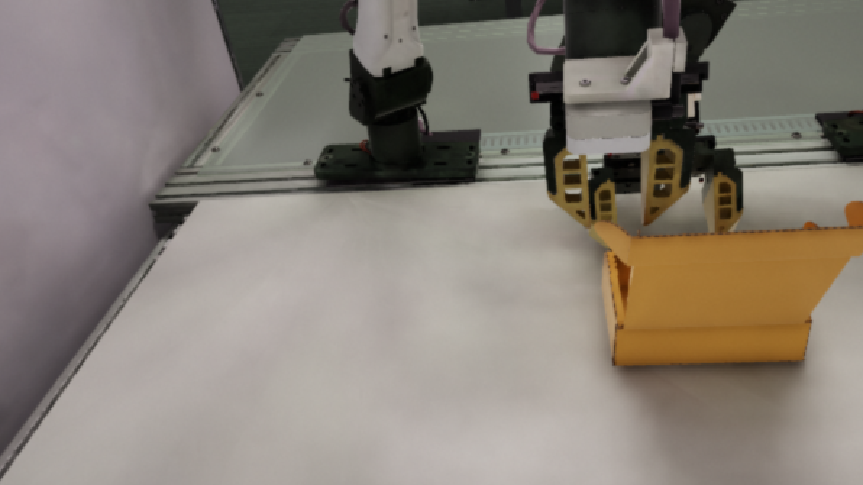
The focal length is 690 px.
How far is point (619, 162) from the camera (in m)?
0.67
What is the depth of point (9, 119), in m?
0.65
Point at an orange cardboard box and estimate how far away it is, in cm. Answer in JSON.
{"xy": [705, 285], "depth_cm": 47.2}
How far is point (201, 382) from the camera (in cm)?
59.4
